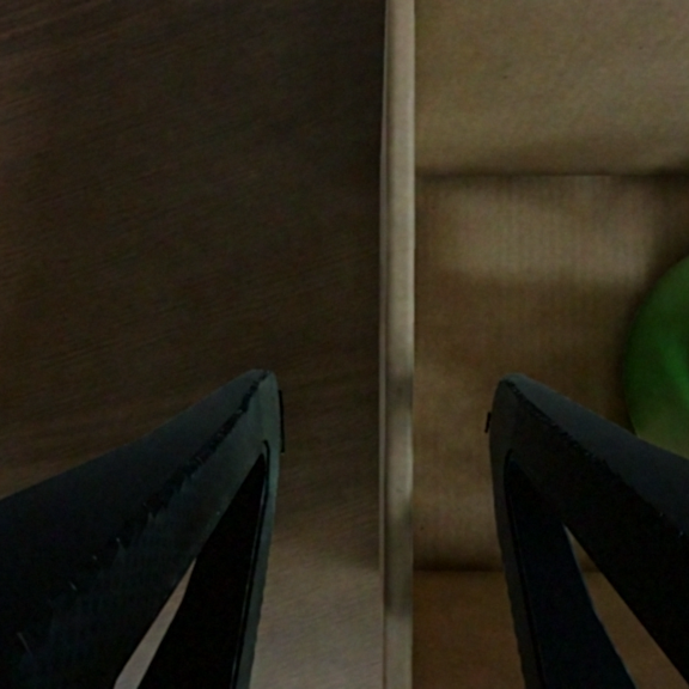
(1) What left-right shift would put the TCP in line with the point at (626, 48) (cm)?
Solution: Right: 5.0 cm.
(2) For alignment with the point at (352, 65), how should the TCP move sideways and vertically in the tool frame (cm)?
Solution: Left: 0.9 cm and up: 3.4 cm.
(3) Camera frame question: should the TCP go up or down to point at the point at (626, 48)?
Solution: Up.
(4) Forward gap along the approach axis between gripper tips and the point at (626, 48) (cm)?
Solution: 5.8 cm.
